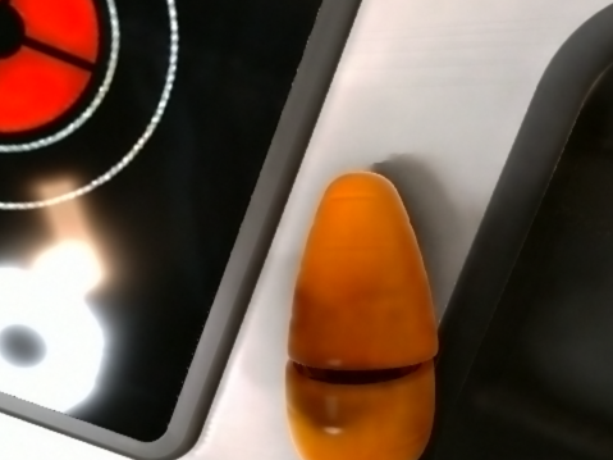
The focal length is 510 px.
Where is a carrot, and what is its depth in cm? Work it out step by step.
Location: (365, 312)
Edges: (297, 278), (427, 278)
Size in the image = 427 - 297 = 130 px
Physical size ≈ 3.0 cm
Distance = focal length × physical size / size in the image = 510 × 3.0 / 130 = 11.8 cm
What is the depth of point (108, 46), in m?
0.13
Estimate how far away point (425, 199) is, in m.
0.14
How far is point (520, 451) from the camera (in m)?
0.20
